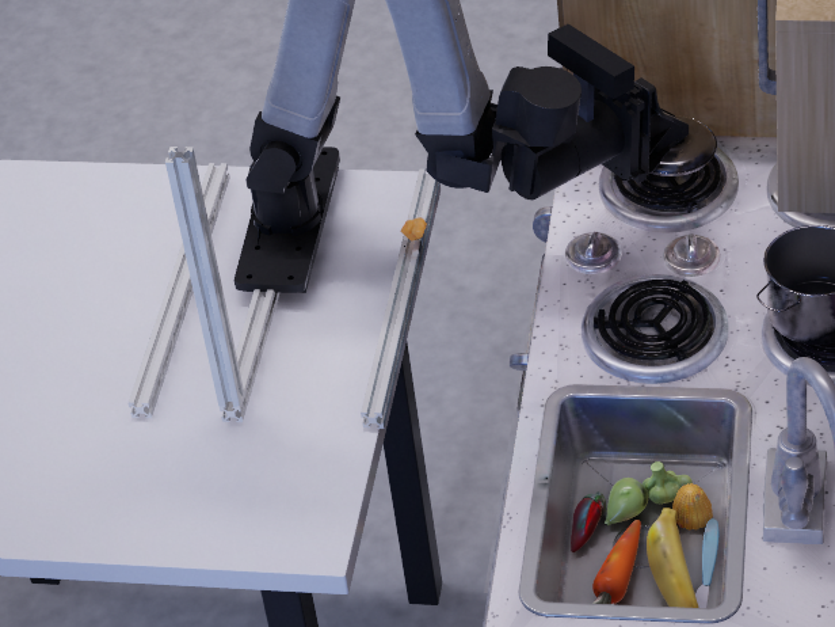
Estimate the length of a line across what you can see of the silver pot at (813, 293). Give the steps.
Physical span: about 11.1 cm
Edges: (808, 344), (810, 225)
Span in the image = sqrt((810 - 808)^2 + (344 - 225)^2) = 119 px
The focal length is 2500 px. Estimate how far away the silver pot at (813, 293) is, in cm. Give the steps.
Distance from the camera = focal length * physical span / span in the image = 2500 * 11.1 / 119 = 233.2 cm
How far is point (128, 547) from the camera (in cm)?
215.2
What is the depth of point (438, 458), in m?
3.03
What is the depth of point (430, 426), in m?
3.07
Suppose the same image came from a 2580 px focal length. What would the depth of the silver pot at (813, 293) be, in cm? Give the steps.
Distance from the camera = focal length * physical span / span in the image = 2580 * 11.1 / 119 = 240.7 cm
